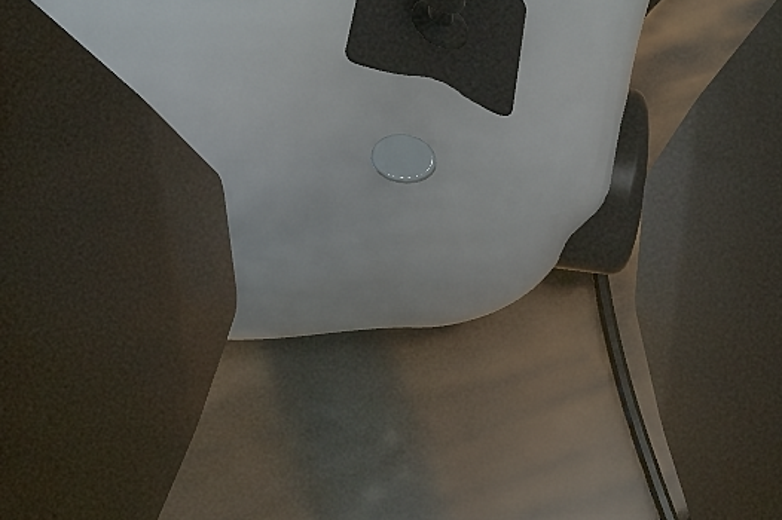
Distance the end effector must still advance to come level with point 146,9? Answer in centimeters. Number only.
7.0

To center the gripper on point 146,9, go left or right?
left

